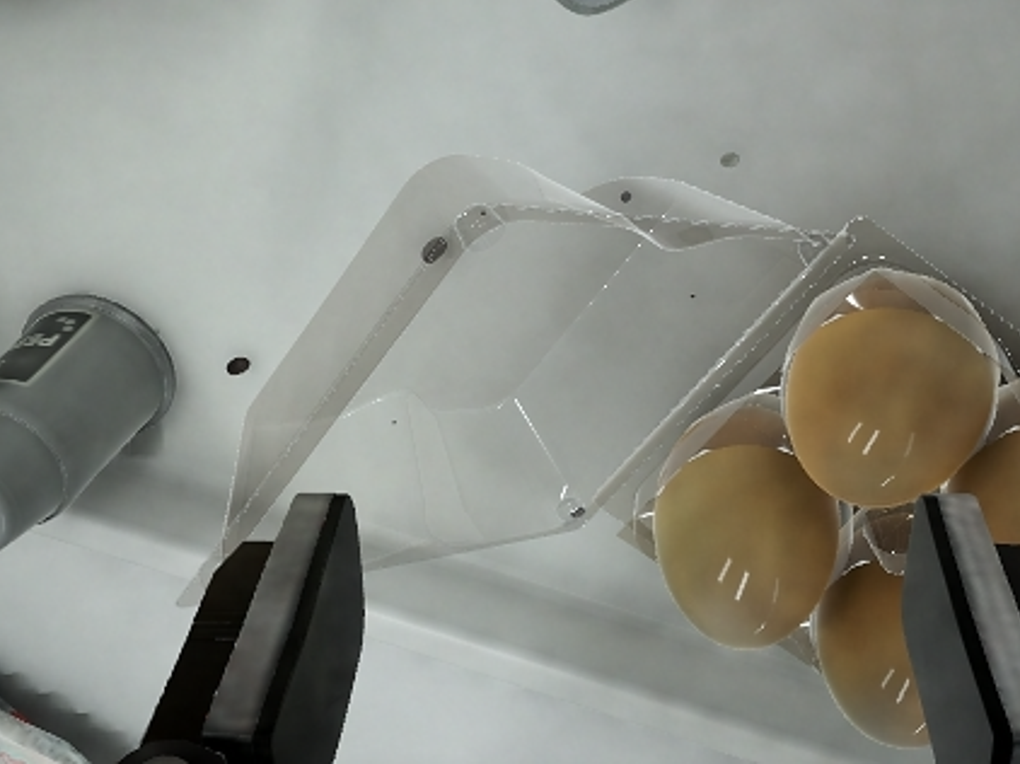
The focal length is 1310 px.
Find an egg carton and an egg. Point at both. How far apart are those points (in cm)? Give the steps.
Egg carton: pixel (511, 322), depth ≈ 28.2 cm
Egg: pixel (910, 373), depth ≈ 27.1 cm
Gap across the image ≈ 8.4 cm
Depth gap = 28.2 - 27.1 = 1.1 cm
Distance = √(gap across the image² + depth gap²) = √(8.4² + 1.1²) = 8.5 cm
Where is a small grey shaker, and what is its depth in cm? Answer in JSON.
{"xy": [1, 421], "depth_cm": 32.0}
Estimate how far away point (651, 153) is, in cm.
31.8
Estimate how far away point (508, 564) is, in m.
0.386
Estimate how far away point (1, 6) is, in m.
0.328
